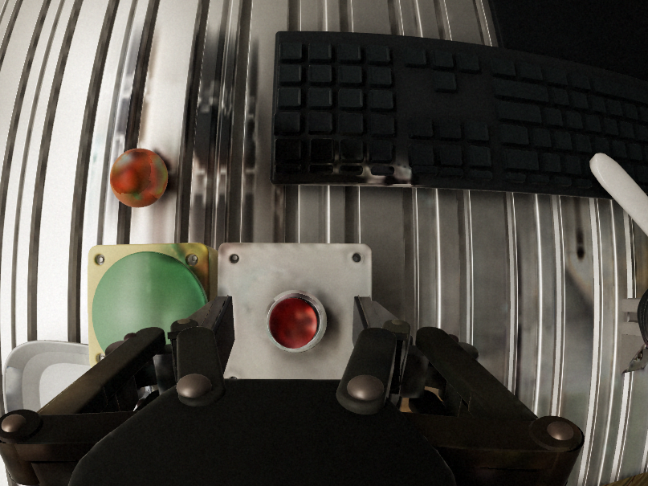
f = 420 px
**Question:** Based on this photo, what's the distance between the black keyboard near <385, 91> and the point at <301, 349>? Tell me briefly.
**Answer:** It's about 18.1cm.

**Question:** How far away from the viewer does the black keyboard near <385, 91> sit? Tell me briefly.
**Answer:** 26.9cm, roughly.

**Question:** Quick one: depth of the orange ball near <144, 177>? Tell me briefly.
**Answer:** Looks like 24.2cm.

**Question:** Need the closer of the point at <10, 391> and the point at <593, 226> to the camera. Tell me briefly.
**Answer:** The point at <10, 391> is nearer.

**Question:** Depth of the point at <301, 349> from the viewer? Tell me briefly.
**Answer:** Its depth is about 18.0cm.

